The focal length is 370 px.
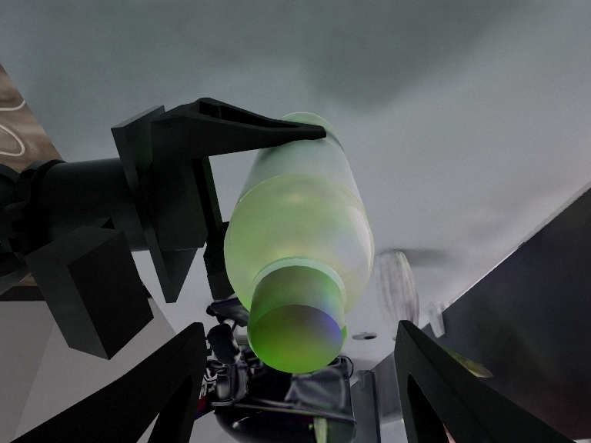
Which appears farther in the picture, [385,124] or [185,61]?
[385,124]

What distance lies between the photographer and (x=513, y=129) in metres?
0.366

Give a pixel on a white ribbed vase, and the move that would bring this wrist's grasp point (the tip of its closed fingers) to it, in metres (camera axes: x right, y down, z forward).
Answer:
[401,279], offset (0.154, 0.050, 0.424)

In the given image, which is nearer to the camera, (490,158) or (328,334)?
(328,334)

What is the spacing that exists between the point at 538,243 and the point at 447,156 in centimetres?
20.8

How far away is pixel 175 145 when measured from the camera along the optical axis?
17.3 centimetres

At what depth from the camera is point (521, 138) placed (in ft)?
1.235

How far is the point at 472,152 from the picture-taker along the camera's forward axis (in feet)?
1.287

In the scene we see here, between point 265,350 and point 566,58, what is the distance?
0.347 meters

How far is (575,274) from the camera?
16.75 inches

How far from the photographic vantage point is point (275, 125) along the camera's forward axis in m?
0.211

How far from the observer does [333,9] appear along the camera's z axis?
10.47 inches

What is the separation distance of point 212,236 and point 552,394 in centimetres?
47.3

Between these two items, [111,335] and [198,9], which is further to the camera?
[198,9]

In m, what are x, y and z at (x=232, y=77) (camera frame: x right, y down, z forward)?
(-0.053, -0.123, 0.311)

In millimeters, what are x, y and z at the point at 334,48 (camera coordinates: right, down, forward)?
(31, -137, 291)

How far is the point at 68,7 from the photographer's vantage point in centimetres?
26.2

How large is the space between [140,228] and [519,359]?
542 mm
